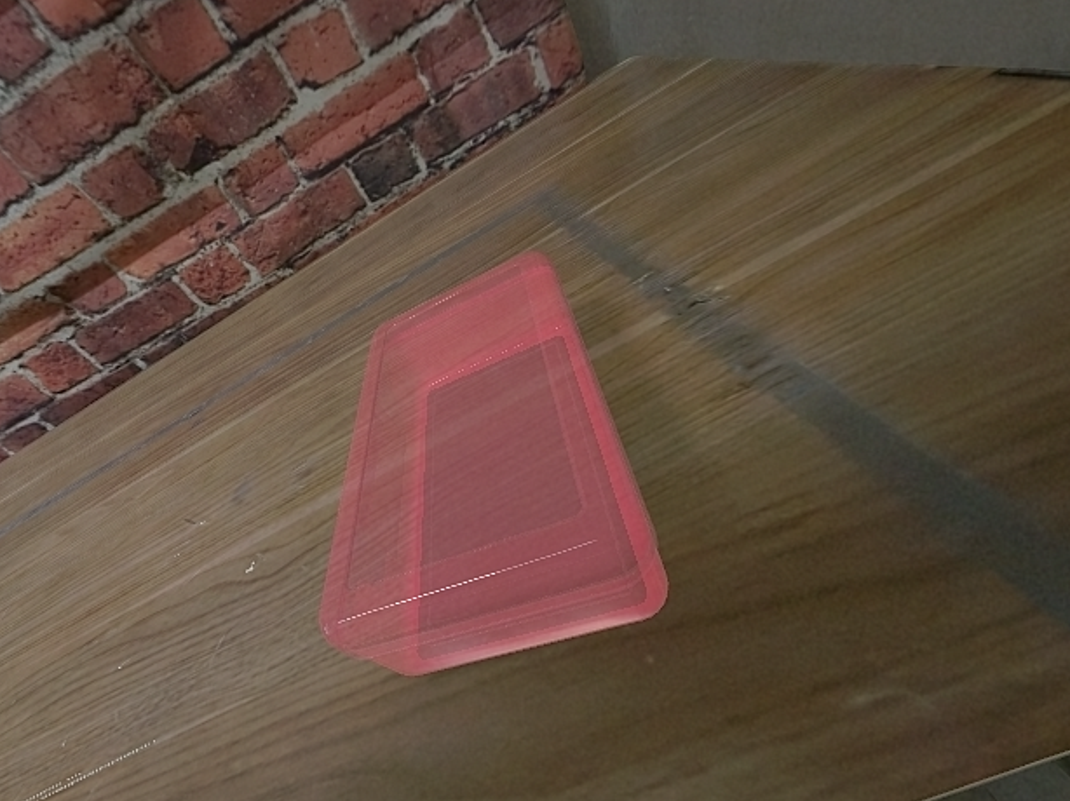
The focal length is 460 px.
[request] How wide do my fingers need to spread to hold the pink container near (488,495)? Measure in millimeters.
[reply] 114 mm
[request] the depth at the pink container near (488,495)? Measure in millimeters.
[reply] 158 mm
